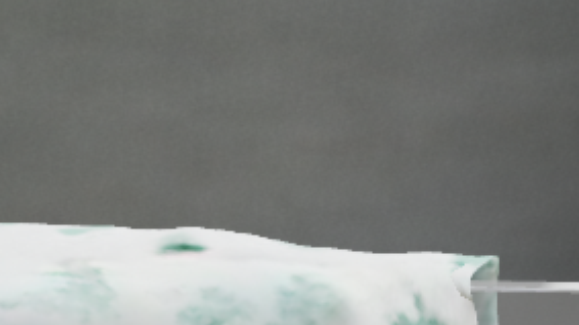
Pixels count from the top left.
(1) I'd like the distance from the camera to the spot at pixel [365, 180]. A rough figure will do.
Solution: 0.63 m or so.
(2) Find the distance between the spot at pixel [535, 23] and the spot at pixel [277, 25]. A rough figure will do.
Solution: I'd say 0.13 m.
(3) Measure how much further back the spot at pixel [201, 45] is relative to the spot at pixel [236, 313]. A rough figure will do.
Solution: That's about 0.39 m.
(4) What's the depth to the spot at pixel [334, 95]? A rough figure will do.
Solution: 0.60 m from the camera.
